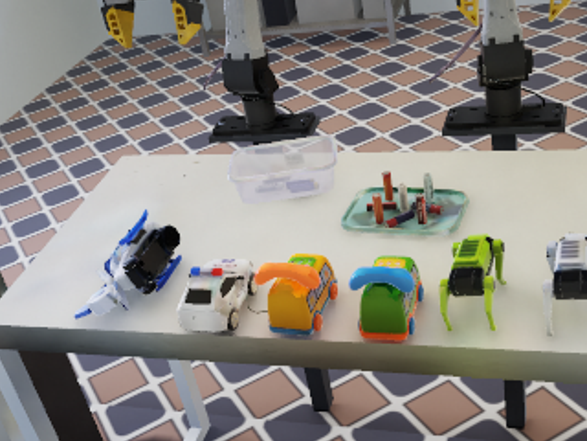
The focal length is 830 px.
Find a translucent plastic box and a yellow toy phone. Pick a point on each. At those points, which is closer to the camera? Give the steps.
Translucent plastic box: pixel (288, 162), depth ≈ 146.6 cm
Yellow toy phone: pixel (294, 294), depth ≈ 104.7 cm
Compare the depths: 104.7 < 146.6
Closer to the camera: yellow toy phone
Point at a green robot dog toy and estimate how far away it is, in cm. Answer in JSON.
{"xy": [468, 282], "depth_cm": 99.7}
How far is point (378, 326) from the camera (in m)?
1.030
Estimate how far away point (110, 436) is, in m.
2.090
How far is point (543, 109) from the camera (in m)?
1.456
